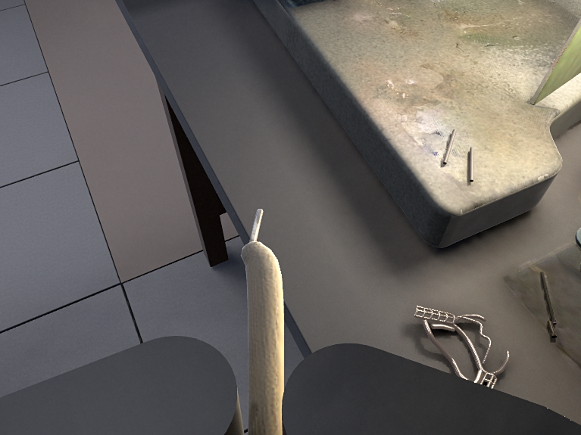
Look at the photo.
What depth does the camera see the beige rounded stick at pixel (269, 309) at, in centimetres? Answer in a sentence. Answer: That's 13.2 cm.
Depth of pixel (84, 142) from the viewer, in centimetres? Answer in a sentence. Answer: Pixel (84, 142) sits about 135.3 cm away.
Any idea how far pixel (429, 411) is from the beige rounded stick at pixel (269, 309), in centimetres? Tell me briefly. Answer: ~5.4 cm
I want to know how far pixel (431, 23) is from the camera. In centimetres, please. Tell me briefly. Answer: 39.4 cm, roughly.
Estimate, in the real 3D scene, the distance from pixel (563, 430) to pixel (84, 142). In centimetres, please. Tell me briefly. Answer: About 141.9 cm, straight-line.
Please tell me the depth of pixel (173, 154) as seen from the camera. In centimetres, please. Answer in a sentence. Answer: The depth is 132.5 cm.
